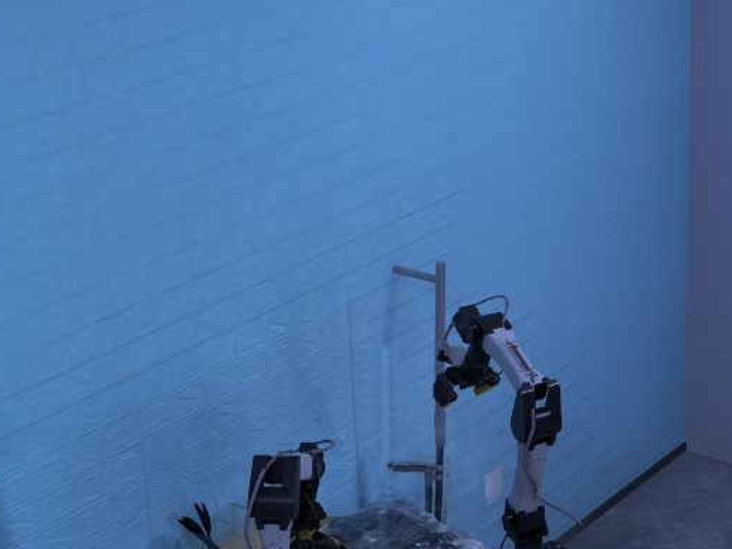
> The surface at 268,481 — depth, in centimeters?
The camera is 328 centimetres from the surface at 268,481.
> Measure the surface at 268,481 to the surface at 302,457, straight line. [centimeters]
14 centimetres or so.
> depth of the surface at 275,542
[centimeters]
The depth is 323 centimetres.
> How far is the surface at 275,542 to the surface at 524,546, in centimeters?
Roughly 66 centimetres in a straight line.
> How far does the surface at 511,358 lie from the point of view of this shot, in centimeters?
Roughly 353 centimetres.
> what depth is the surface at 491,383 at
[centimeters]
It's roughly 377 centimetres from the lens.
> If you measured straight from the surface at 511,358 to the surface at 491,383 with a ruler, what would you get, in centimeters?
Roughly 26 centimetres.
